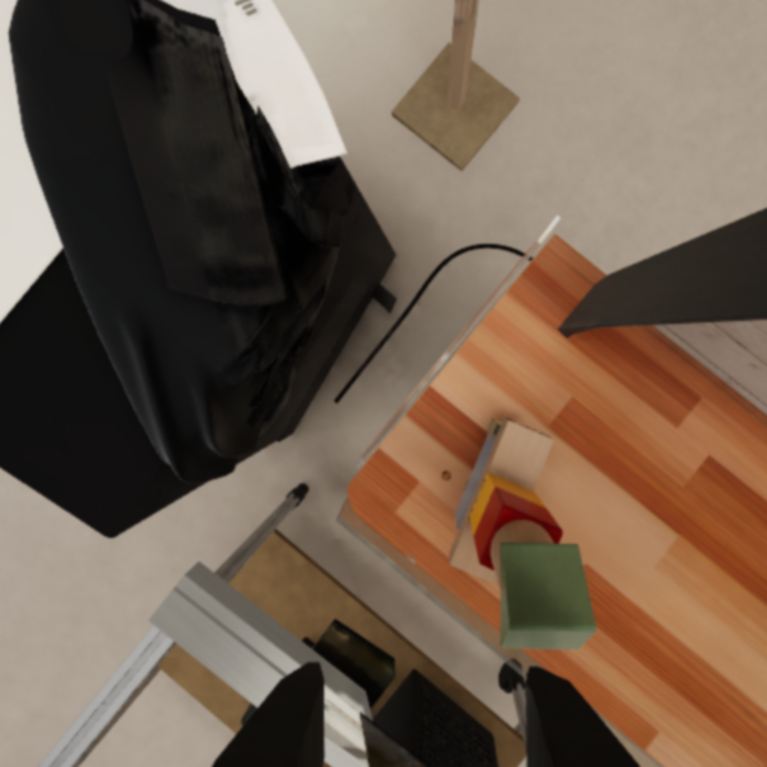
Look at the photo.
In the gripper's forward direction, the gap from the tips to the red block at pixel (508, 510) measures 8 centimetres.
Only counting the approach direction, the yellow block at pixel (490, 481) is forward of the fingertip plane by 12 centimetres.
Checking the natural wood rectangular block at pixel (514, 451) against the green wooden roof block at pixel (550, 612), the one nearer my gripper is the green wooden roof block.
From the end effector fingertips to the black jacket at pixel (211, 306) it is 32 centimetres.
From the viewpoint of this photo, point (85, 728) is 34 centimetres away.
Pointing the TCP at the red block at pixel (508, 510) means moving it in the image up.
